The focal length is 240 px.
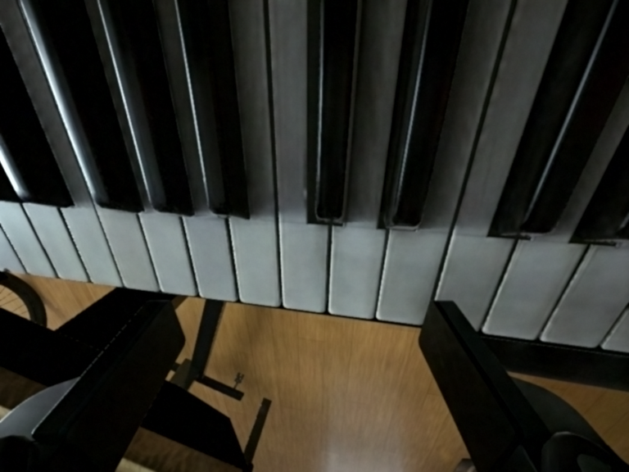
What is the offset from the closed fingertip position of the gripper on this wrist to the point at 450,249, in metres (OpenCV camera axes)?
(0.059, -0.017, 0.001)

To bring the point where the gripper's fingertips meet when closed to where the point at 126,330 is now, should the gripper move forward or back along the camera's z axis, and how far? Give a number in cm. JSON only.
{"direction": "back", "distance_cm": 2.8}

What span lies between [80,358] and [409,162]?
1.719 ft

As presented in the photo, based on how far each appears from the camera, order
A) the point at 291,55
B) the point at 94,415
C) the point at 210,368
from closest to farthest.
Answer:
the point at 94,415 → the point at 291,55 → the point at 210,368

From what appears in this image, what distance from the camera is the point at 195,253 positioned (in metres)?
0.120

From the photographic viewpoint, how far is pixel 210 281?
126 mm

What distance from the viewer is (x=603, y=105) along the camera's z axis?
63mm

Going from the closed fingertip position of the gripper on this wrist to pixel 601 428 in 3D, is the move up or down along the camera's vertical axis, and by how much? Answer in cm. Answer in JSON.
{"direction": "down", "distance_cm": 90.8}

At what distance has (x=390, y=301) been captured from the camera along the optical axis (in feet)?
0.366

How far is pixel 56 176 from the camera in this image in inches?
4.53

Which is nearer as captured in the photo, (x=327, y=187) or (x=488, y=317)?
(x=327, y=187)

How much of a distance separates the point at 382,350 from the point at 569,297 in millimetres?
1235

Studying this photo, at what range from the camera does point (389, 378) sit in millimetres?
1267

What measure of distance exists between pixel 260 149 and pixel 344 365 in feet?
4.625

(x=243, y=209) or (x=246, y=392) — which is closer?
(x=243, y=209)

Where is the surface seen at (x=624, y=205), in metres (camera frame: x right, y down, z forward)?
(0.096, -0.009, 0.074)

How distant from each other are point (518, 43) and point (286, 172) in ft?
0.264

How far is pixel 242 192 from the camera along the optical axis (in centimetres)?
10.0

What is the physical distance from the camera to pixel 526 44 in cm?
6.8

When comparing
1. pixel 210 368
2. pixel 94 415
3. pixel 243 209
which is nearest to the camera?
pixel 94 415

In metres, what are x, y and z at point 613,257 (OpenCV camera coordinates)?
(0.108, 0.008, 0.087)

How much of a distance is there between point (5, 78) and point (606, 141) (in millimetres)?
218

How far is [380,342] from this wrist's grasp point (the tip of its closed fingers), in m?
1.220

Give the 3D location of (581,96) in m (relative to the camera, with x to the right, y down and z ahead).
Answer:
(0.071, -0.037, 0.063)

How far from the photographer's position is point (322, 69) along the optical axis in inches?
2.81

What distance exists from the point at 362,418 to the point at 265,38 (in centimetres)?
186.0

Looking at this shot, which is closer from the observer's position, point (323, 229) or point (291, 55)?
point (291, 55)
